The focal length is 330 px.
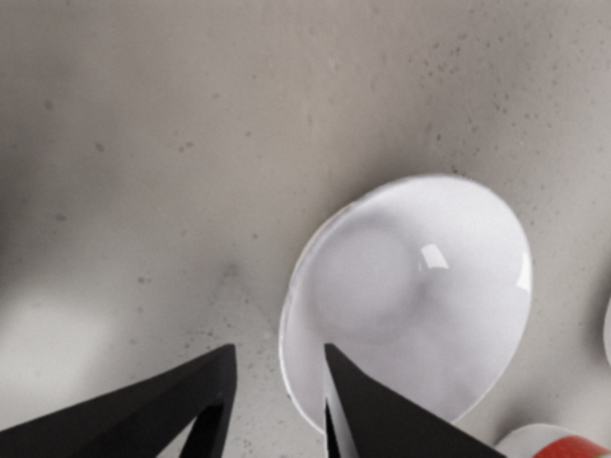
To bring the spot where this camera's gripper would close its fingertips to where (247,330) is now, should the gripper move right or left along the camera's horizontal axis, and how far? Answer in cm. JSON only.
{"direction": "left", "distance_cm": 2.2}

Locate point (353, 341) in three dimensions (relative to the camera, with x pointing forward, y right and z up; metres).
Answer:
(0.175, 0.026, -0.060)

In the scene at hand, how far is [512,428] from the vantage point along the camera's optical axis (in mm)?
255

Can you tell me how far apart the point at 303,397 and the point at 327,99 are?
130 mm

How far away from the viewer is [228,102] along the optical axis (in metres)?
0.145

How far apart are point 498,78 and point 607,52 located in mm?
89

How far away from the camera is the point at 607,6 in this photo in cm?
19.5

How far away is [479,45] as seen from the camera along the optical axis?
0.175 m

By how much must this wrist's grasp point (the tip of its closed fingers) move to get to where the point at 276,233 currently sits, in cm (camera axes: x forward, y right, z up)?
(6.2, -0.6, 3.9)

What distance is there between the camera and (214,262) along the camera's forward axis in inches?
6.24

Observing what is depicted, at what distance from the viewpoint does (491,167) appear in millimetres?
195

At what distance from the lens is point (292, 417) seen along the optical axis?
0.626ft

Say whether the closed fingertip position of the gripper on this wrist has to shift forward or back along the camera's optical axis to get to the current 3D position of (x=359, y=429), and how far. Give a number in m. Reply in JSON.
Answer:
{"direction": "back", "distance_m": 0.059}

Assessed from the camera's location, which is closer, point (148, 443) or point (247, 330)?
point (148, 443)

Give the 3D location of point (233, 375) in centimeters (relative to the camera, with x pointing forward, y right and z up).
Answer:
(9.8, -2.1, -4.3)

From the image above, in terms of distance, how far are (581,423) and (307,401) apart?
309 mm

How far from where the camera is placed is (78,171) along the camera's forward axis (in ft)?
0.443

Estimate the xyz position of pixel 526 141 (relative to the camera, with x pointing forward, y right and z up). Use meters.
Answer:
(0.198, 0.136, 0.054)

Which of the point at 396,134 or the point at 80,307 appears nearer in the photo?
the point at 80,307

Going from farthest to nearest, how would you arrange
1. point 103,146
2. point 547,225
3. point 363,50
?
1. point 547,225
2. point 363,50
3. point 103,146

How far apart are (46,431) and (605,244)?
327 millimetres

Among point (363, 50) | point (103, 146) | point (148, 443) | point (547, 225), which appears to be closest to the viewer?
point (148, 443)

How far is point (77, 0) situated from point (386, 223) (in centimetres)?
15.5

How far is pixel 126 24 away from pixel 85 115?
0.038 metres

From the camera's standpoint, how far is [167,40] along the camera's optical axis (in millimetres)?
134

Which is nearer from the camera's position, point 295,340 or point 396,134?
point 295,340

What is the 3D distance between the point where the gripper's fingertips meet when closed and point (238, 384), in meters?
0.089
